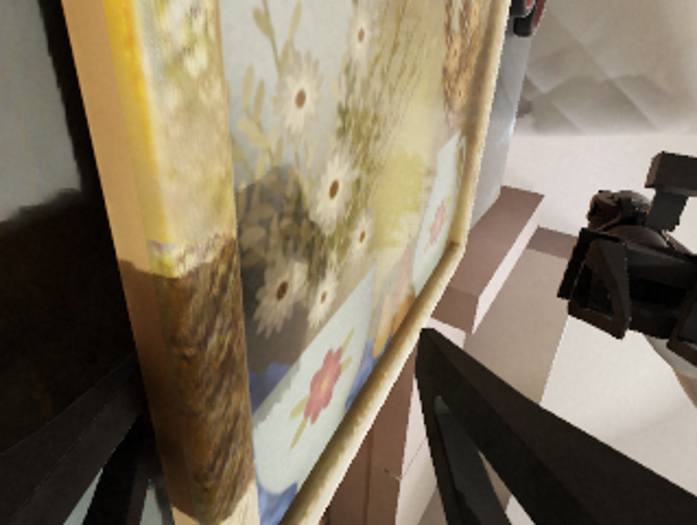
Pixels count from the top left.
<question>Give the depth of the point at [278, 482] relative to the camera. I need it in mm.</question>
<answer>162 mm</answer>
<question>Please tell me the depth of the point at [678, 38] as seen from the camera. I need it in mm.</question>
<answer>469 mm</answer>
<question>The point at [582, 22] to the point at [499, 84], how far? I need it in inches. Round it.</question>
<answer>7 in</answer>
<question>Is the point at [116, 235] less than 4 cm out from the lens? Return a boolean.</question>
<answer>False</answer>
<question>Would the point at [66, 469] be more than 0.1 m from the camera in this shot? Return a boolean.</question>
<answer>False</answer>
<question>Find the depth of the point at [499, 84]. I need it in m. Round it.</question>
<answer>0.36 m</answer>
